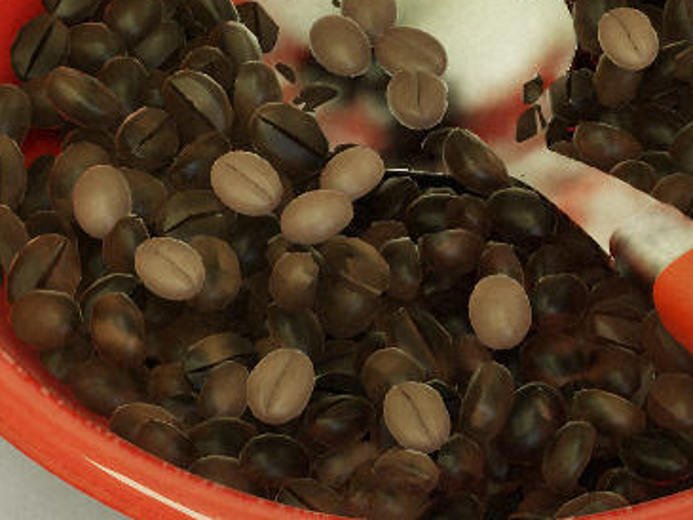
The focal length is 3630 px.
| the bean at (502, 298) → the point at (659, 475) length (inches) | 1.1 |
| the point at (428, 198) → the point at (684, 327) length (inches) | 2.2 |
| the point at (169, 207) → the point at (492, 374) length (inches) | 2.0 |
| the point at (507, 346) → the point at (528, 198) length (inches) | 0.9 |
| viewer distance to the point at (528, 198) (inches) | 17.9 |
